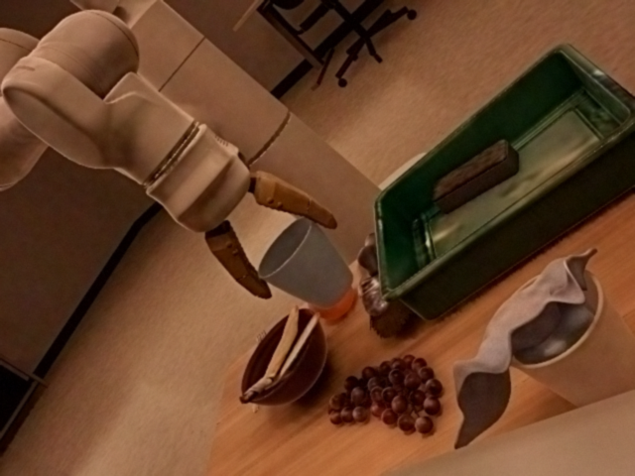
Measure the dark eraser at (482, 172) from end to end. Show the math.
True size ≈ 13.3 cm
Opposite edges: (433, 203), (516, 152)
Size in pixels = √((516 − 433)² + (203 − 152)²) = 97 px
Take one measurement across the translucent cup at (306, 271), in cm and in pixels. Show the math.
True size ≈ 7.1 cm
Opposite edges: (292, 295), (327, 237)
Size in pixels = √((327 − 292)² + (295 − 237)²) = 68 px
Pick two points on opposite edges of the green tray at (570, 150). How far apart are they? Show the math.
True size ≈ 34.4 cm
Opposite edges: (380, 295), (625, 89)
Size in pixels = √((625 − 380)² + (295 − 89)²) = 320 px
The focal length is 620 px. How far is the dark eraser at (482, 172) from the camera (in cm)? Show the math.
Depth = focal length × true size ÷ size in pixels = 620 × 13.3 ÷ 97 = 85.0 cm
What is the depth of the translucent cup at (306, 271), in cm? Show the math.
Depth = focal length × true size ÷ size in pixels = 620 × 7.1 ÷ 68 = 64.7 cm
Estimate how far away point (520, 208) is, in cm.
64.8
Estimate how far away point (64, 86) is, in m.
0.521
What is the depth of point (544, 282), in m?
0.482
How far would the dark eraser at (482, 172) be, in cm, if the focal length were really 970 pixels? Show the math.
Depth = focal length × true size ÷ size in pixels = 970 × 13.3 ÷ 97 = 133.0 cm
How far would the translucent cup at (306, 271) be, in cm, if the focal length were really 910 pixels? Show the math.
Depth = focal length × true size ÷ size in pixels = 910 × 7.1 ÷ 68 = 95.0 cm
